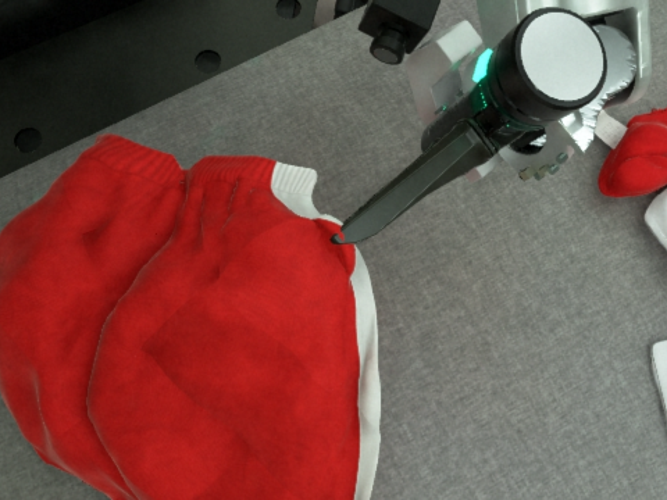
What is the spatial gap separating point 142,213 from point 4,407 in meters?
0.178

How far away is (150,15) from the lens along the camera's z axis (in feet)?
2.409

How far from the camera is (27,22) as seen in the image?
673mm

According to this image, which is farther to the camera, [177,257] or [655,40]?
[655,40]

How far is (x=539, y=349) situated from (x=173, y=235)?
25.6 cm

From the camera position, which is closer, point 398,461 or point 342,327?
point 342,327

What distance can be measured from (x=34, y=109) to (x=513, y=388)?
55.6 centimetres

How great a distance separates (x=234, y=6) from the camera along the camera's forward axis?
739 millimetres

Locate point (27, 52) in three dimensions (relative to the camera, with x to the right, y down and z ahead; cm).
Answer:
(-32.1, -20.8, 72.3)

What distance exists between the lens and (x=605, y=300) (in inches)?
18.25

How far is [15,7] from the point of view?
0.657 m

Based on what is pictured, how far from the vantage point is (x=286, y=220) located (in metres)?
0.312

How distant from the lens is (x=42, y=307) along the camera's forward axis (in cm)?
35.4

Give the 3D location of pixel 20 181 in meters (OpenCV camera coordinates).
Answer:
(-0.232, -0.051, 0.511)

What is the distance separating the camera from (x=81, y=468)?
1.252 ft

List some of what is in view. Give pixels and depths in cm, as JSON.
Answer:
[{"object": "red garment", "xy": [211, 310], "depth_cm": 31.0}]

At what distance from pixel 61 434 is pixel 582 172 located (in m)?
0.381

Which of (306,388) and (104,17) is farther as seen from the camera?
(104,17)
